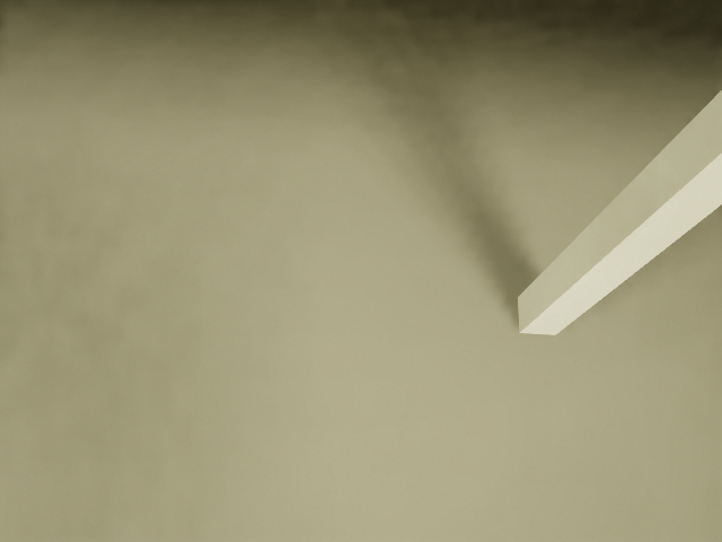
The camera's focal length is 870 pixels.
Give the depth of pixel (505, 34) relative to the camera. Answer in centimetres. Around 104.3 cm
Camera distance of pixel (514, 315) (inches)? Around 36.2 in
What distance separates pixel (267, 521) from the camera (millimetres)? Around 811 mm
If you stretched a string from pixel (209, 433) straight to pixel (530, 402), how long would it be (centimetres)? Around 32.5 cm
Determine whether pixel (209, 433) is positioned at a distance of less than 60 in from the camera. Yes
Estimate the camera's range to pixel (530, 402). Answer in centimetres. Around 88.8 cm
